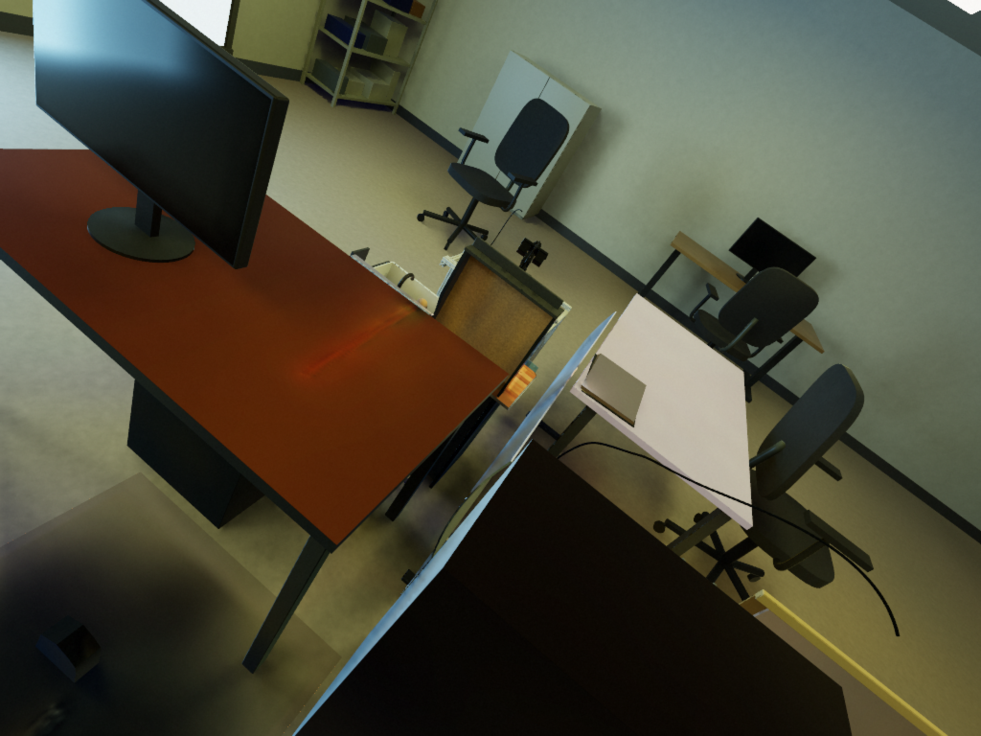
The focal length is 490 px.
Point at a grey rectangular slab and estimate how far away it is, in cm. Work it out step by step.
Pixel: (610, 393)
Endpoints: (589, 370), (639, 406)
Size in pixels = √((639 - 589)² + (406 - 370)²) = 62 px
True size ≈ 21.5 cm
Depth = focal length × true size / size in pixels = 490 × 21.5 / 62 = 169.9 cm
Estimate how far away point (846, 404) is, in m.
1.728
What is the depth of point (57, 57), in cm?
96.5
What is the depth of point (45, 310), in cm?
166.6
